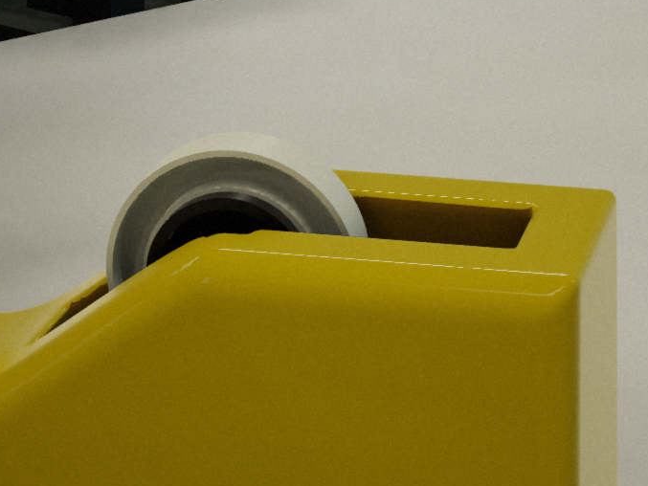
The actual distance between the spot at pixel (178, 210) and the spot at pixel (122, 476) is close to 4.1 cm.
Relative to the camera, the spot at pixel (401, 60) sits at a depth of 83.7 cm.
The picture puts the spot at pixel (152, 137) at a depth of 75.3 cm.
